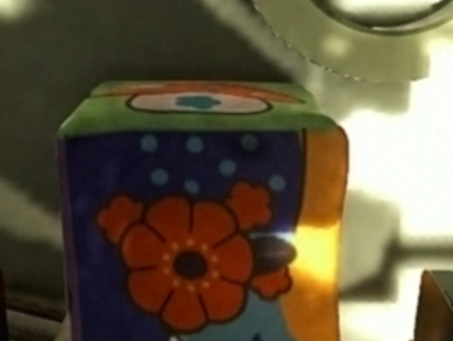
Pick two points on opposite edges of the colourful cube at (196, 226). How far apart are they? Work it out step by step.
Physical size: about 7.8 cm
Endpoints: (61, 226), (340, 226)
Size in pixels = 340 - 61 = 279 px
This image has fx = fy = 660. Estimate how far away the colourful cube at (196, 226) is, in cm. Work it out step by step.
Depth = focal length * physical size / size in pixels = 660 * 7.8 / 279 = 18.5 cm
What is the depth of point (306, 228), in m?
0.180
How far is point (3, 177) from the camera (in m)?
0.260
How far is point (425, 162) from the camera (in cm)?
25.9
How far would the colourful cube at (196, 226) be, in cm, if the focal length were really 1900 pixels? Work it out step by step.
Depth = focal length * physical size / size in pixels = 1900 * 7.8 / 279 = 53.1 cm
